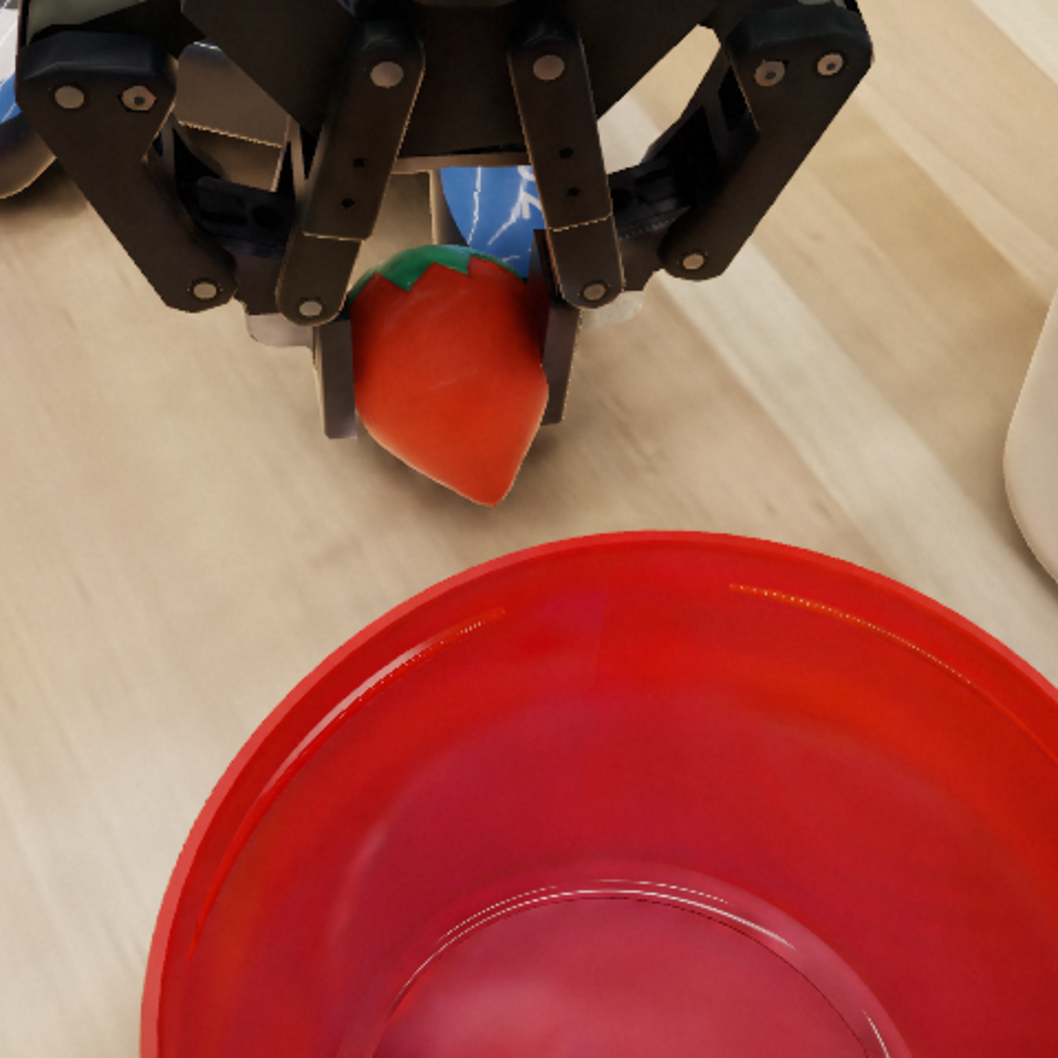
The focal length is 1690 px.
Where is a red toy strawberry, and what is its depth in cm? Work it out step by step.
Position in the image: (428, 360)
Edges: (442, 245), (457, 493)
Size in pixels = √((457 - 442)² + (493 - 245)²) = 248 px
Actual size ≈ 4.8 cm
Depth = focal length · actual size / size in pixels = 1690 · 4.8 / 248 = 32.7 cm
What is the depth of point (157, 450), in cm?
34.9
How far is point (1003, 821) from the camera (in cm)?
25.6
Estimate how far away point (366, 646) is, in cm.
23.4
